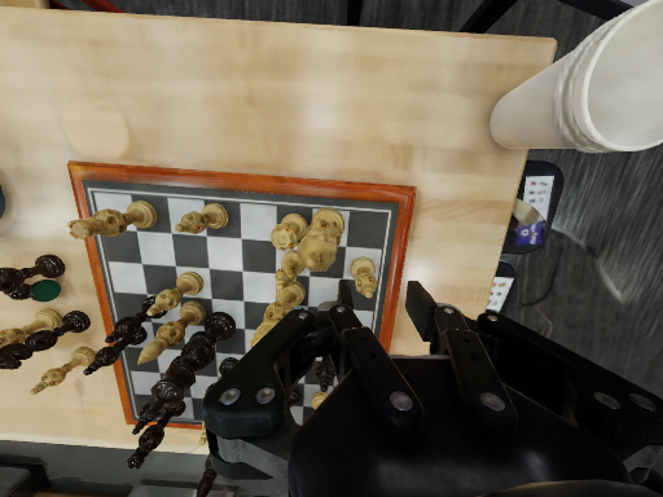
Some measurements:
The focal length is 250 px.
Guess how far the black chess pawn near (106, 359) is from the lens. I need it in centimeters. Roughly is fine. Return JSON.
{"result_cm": 27}

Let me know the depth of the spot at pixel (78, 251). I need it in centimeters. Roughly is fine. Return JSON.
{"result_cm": 31}

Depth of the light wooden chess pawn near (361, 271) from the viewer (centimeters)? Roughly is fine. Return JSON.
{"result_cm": 26}

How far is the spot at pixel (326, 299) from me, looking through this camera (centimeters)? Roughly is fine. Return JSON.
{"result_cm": 30}

